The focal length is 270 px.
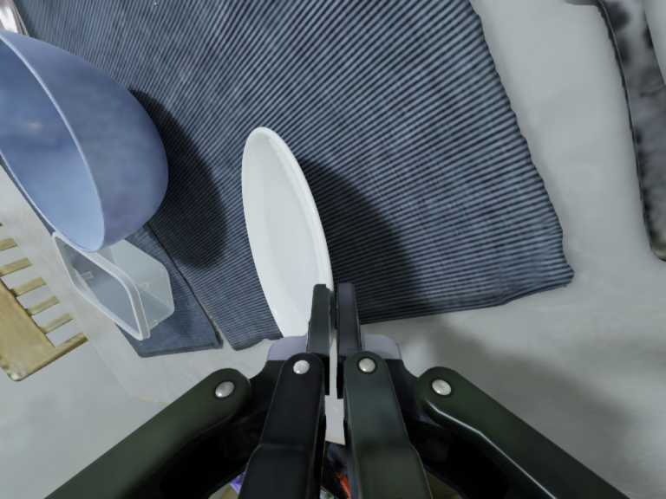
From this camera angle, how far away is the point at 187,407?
0.063m

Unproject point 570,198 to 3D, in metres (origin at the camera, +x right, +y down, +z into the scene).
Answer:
(0.105, -0.023, 0.120)

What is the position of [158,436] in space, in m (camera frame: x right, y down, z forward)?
(-0.037, 0.040, 0.058)

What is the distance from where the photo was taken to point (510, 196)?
0.128 metres

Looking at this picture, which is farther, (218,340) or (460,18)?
(218,340)

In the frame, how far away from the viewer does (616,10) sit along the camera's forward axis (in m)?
0.090

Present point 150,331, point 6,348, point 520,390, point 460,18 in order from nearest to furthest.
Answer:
point 460,18, point 520,390, point 150,331, point 6,348

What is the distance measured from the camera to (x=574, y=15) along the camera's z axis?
0.098m

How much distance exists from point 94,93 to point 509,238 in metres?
0.256

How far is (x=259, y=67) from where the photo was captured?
163mm

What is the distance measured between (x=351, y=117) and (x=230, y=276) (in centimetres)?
19.3

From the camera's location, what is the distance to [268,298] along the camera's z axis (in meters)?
0.217

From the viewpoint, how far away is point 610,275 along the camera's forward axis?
0.125 m

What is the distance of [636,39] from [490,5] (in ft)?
0.164

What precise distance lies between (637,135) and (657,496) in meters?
0.207

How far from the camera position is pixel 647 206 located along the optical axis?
0.107 meters

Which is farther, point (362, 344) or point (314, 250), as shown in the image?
point (314, 250)
